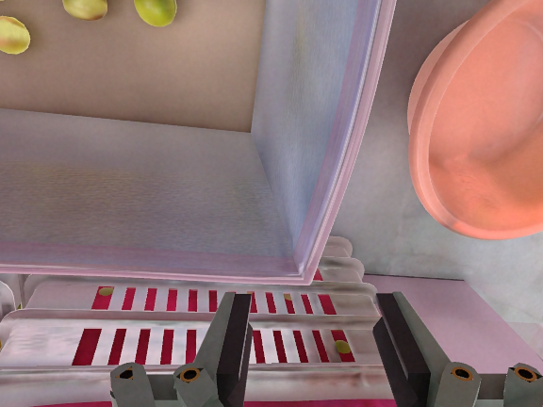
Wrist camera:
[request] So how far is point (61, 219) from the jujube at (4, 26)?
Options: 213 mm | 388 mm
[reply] 213 mm
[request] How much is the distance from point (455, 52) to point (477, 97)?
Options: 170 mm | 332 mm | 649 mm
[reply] 170 mm
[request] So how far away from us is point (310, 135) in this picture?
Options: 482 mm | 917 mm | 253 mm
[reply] 253 mm
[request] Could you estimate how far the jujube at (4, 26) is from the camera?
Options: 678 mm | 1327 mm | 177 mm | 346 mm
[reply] 346 mm
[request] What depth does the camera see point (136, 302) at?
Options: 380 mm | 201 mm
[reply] 380 mm
